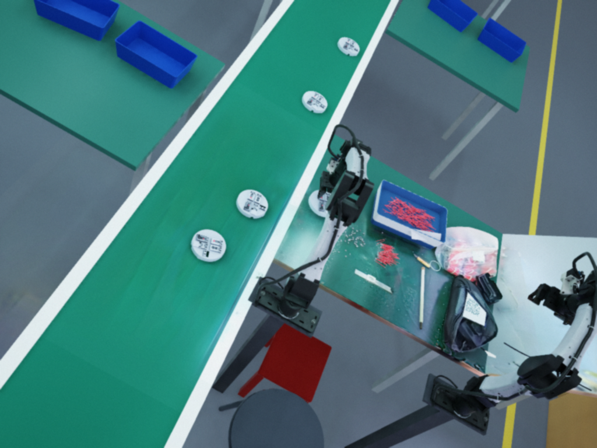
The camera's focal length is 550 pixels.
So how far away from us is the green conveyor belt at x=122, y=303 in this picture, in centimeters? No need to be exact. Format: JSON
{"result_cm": 150}
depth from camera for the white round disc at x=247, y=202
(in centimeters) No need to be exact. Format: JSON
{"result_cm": 182}
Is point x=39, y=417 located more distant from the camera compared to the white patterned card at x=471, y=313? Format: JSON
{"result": false}
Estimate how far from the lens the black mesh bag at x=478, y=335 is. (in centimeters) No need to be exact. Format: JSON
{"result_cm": 181}
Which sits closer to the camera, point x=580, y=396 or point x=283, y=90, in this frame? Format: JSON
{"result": "point x=283, y=90"}
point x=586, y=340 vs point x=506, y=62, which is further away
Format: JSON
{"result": "point x=506, y=62"}
